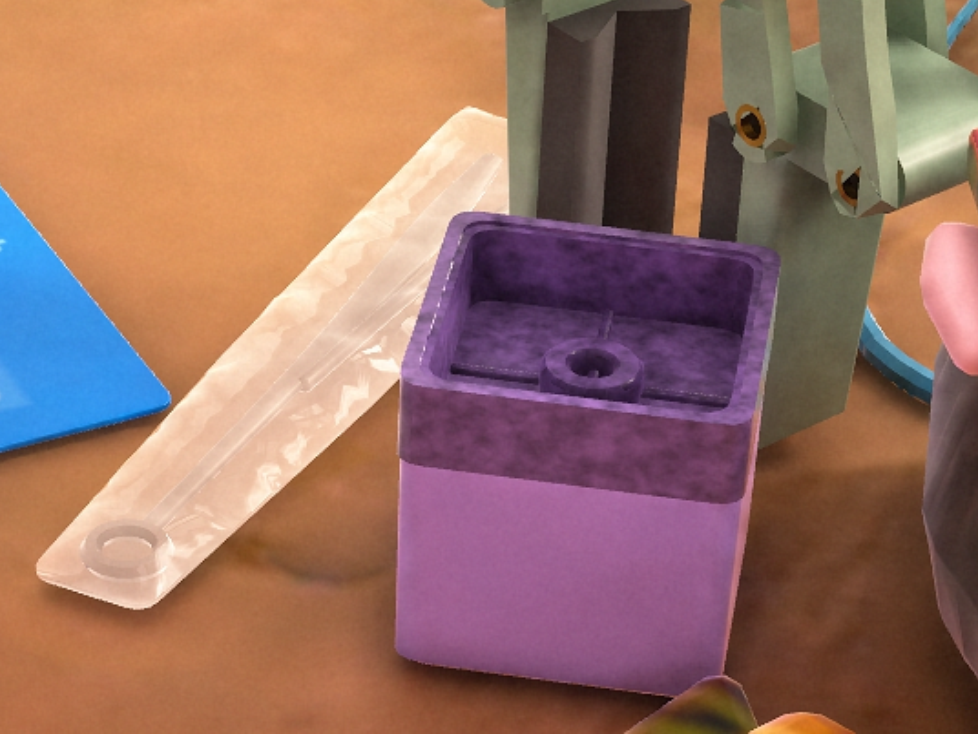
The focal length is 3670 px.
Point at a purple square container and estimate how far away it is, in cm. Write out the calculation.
Pixel: (526, 346)
Edges: (544, 679), (603, 226)
Size in pixels = sqrt((603 - 544)^2 + (679 - 226)^2) = 457 px
True size: about 6.2 cm
Distance = focal length * true size / size in pixels = 3670 * 6.2 / 457 = 49.8 cm
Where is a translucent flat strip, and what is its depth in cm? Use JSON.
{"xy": [334, 371], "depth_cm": 53.7}
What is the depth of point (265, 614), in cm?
49.8
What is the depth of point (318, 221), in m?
0.588
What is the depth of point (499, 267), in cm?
50.3
